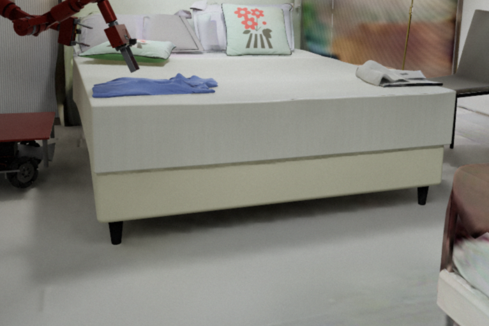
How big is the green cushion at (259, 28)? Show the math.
Real size ≈ 38.8 cm
Edges: (226, 29), (285, 28)
Size in pixels = √((285 - 226)² + (29 - 28)²) = 59 px
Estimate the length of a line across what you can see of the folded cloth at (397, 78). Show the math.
Real size ≈ 39.0 cm
Edges: (356, 69), (434, 86)
Size in pixels = √((434 - 356)² + (86 - 69)²) = 80 px
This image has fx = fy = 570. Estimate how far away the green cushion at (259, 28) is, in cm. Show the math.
Distance = focal length · real size / size in pixels = 570 · 38.8 / 59 = 374.8 cm
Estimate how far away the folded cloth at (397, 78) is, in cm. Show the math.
Distance = focal length · real size / size in pixels = 570 · 39.0 / 80 = 277.9 cm
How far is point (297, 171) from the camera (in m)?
2.24
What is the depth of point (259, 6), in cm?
395.3
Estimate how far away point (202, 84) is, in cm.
226.1
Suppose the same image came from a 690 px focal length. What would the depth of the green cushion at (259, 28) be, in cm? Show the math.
Distance = focal length · real size / size in pixels = 690 · 38.8 / 59 = 453.8 cm
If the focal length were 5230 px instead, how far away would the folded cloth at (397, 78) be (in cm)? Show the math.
Distance = focal length · real size / size in pixels = 5230 · 39.0 / 80 = 2549.6 cm
